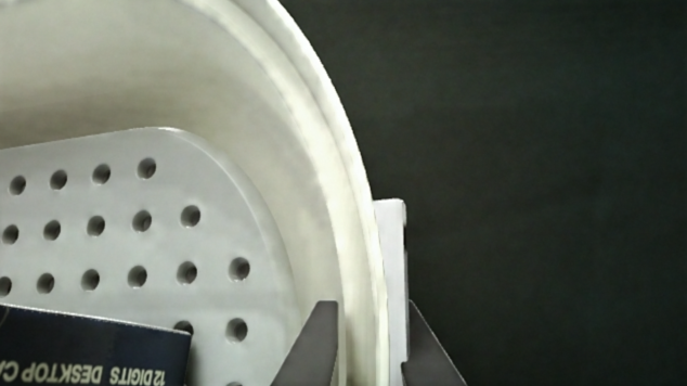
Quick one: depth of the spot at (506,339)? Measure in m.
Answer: 0.18 metres
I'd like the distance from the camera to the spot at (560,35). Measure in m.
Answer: 0.20 metres
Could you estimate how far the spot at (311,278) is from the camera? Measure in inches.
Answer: 7 inches
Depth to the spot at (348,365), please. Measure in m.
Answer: 0.13 metres
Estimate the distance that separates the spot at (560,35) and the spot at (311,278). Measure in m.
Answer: 0.10 metres
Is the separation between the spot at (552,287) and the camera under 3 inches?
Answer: no
